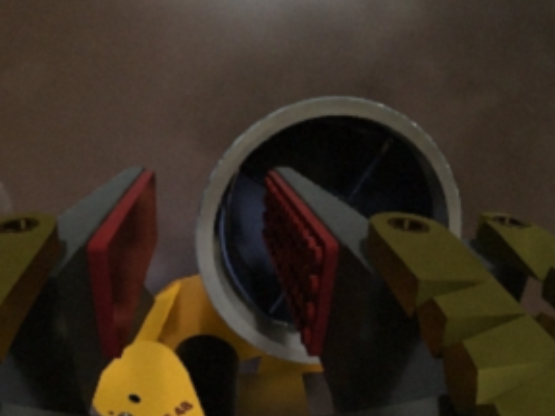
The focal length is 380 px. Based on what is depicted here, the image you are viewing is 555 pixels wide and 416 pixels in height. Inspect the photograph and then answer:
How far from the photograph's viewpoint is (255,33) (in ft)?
0.615

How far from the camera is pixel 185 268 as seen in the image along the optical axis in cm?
19.3

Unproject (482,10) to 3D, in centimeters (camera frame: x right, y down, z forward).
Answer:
(13.7, -12.2, 19.6)

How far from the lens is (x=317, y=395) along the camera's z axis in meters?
0.202

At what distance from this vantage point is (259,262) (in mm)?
145

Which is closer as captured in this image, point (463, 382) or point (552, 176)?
point (463, 382)

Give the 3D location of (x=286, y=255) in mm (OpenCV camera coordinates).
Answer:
(2, 10, 82)

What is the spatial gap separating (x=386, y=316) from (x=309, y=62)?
0.171 m

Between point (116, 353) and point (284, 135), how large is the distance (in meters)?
0.100

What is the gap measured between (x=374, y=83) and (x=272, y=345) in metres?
0.145

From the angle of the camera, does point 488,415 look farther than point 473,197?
No

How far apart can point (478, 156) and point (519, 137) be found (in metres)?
0.036

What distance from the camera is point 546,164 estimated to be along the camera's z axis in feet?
0.670

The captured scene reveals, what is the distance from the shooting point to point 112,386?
0.118m

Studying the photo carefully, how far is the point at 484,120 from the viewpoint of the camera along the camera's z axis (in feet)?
0.654

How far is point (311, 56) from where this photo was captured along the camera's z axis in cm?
19.0

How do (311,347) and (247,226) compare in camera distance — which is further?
(247,226)
